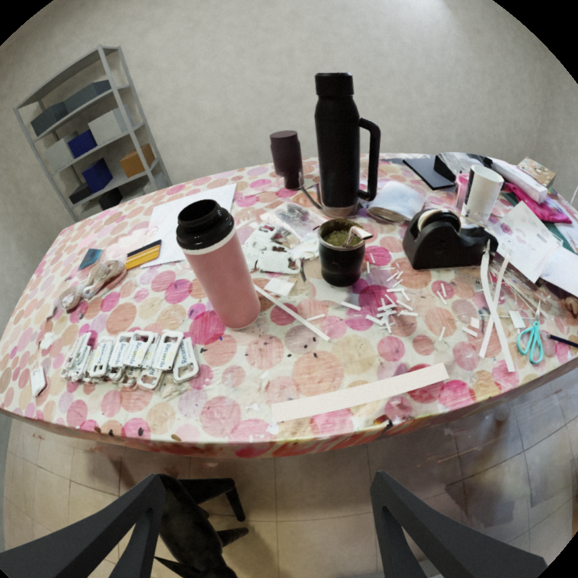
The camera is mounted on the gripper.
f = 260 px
Prompt: How do the black tape dispenser at x=447, y=241 and the pink thermos at x=214, y=243 compare, which is closer to the camera?
Response: The pink thermos.

Prompt: The blank bottle opener at x=272, y=263 is less than 1000 millimetres from camera, true? Answer yes or no.
Response: Yes.

Prompt: Who's farther from the camera here, the crumpled brown cloth at x=567, y=303 or the surface at x=520, y=209?
Response: The surface at x=520, y=209.

Prompt: Which is closer: the surface at x=558, y=284, the surface at x=149, y=247?
Response: The surface at x=558, y=284.

